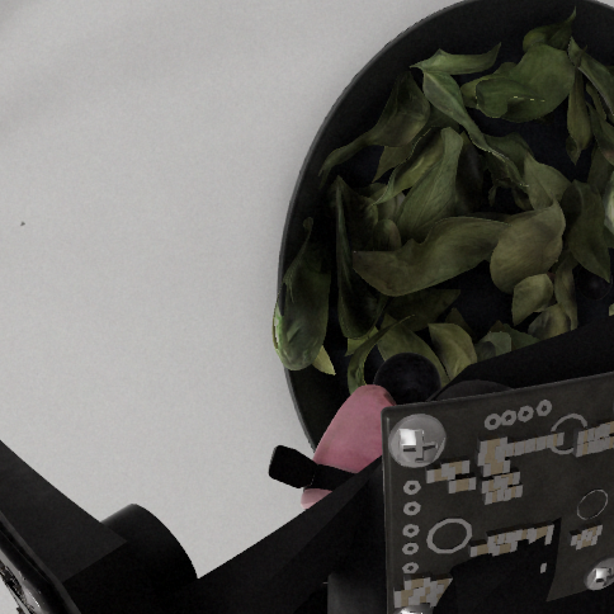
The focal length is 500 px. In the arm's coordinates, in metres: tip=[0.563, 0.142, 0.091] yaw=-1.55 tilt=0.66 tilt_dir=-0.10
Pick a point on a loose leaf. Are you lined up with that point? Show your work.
Loose leaf: at (448, 237)
Where the gripper would land, going straight down: (340, 331)
Error right in the picture ≈ 0.036 m
Error up in the picture ≈ 0.033 m
Picture right, in the arm's axes = (cos(yaw), sin(yaw)) = (cos(-1.55), sin(-1.55)) = (0.021, -1.000)
Picture up, in the arm's axes = (-sin(yaw), cos(yaw)) = (1.000, 0.021)
Move = error right × picture right + error up × picture up = 0.036 × (0.021, -1.000) + 0.033 × (1.000, 0.021) = (0.034, -0.035) m
Goal = tip + move = (0.563, 0.142) + (0.034, -0.035) = (0.597, 0.107) m
Distance to move = √(0.034² + (-0.035)²) = 0.049 m
Lined up (within 0.02 m)? 0.049 ≥ 0.02, so no
